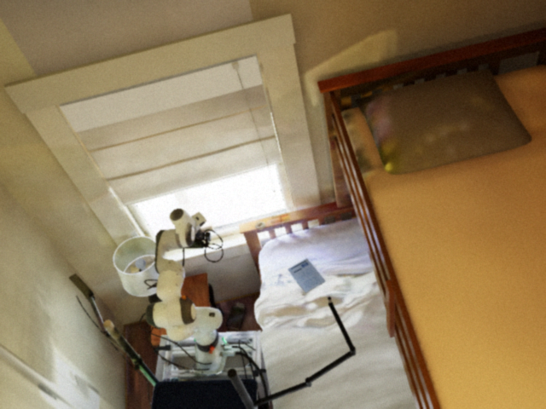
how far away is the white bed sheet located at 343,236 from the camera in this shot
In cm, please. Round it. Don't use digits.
three hundred thirty-two centimetres
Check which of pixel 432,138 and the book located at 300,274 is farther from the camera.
the book located at 300,274
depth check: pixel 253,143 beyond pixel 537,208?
yep
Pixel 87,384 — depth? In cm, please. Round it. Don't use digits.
three hundred twenty-six centimetres
